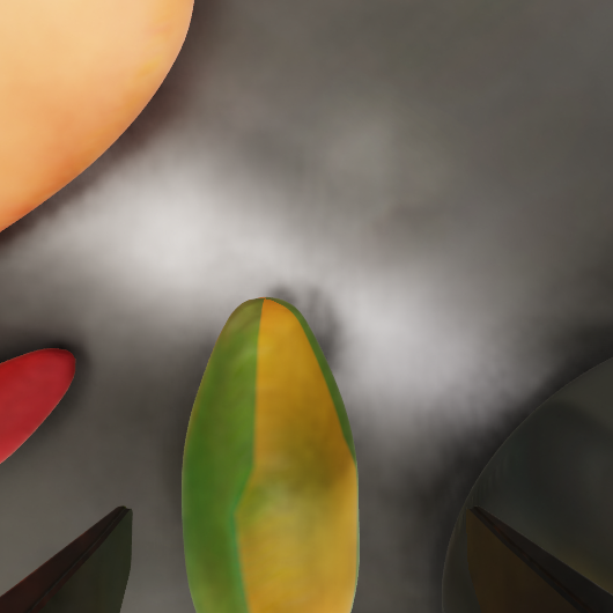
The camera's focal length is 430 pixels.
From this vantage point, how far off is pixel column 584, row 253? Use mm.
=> About 129 mm.
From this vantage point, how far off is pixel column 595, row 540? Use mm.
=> About 104 mm.
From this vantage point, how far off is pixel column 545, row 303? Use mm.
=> About 131 mm.
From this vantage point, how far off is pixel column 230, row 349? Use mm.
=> About 86 mm.
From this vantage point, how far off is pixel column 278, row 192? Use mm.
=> About 103 mm.
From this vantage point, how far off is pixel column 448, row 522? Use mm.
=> About 151 mm.
